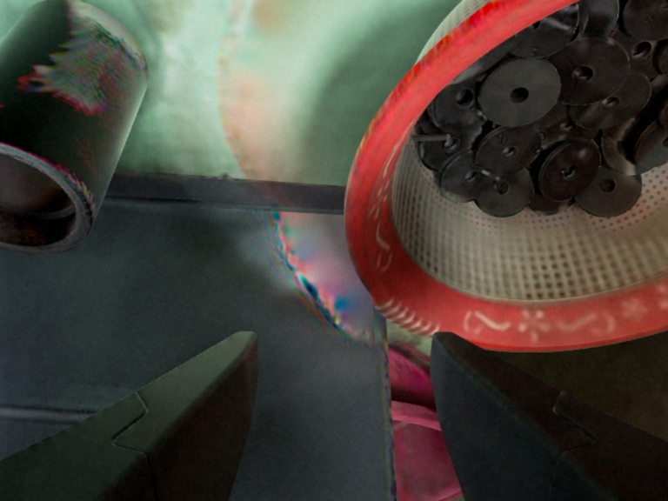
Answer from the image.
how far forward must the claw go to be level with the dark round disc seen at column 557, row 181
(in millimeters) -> 143
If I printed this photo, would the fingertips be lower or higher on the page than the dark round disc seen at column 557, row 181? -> Lower
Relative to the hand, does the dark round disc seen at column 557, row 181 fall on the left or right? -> right
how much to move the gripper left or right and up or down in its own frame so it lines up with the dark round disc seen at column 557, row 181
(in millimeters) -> 102 right and 13 down
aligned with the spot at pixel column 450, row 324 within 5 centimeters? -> No
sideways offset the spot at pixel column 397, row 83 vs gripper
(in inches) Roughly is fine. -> 1 right
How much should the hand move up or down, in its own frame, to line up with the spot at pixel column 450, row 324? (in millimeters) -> 69 down
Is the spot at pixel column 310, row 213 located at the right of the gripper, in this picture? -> No
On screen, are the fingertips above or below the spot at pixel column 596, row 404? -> Above
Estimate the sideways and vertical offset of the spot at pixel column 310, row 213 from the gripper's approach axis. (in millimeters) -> 16 left and 45 down
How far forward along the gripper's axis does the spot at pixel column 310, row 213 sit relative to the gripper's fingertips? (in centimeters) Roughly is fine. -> 18
